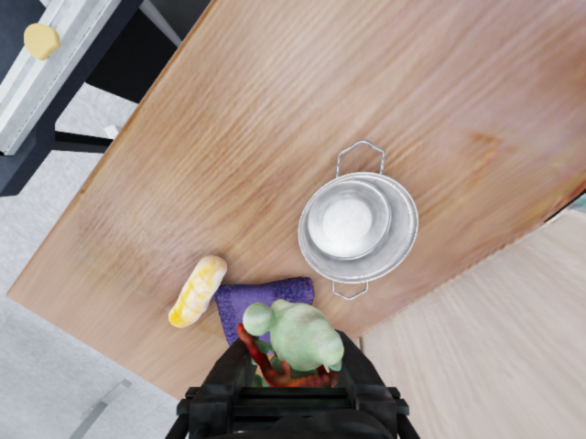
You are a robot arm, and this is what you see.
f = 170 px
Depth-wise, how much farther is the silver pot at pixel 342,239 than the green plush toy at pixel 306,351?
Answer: 0.095 m
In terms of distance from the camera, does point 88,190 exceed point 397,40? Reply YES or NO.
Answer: YES
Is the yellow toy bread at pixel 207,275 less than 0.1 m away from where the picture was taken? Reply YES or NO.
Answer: NO
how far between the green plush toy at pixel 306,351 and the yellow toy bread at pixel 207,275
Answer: 0.124 m
